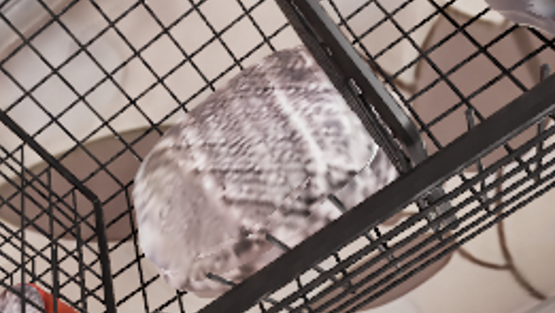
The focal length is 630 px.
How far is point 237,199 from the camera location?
0.634ft

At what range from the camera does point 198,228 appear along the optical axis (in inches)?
7.71

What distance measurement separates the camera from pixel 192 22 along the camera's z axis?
0.959 ft

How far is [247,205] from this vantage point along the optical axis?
19.1 cm

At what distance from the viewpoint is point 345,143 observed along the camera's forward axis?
0.188 metres

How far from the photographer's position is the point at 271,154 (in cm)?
19.6
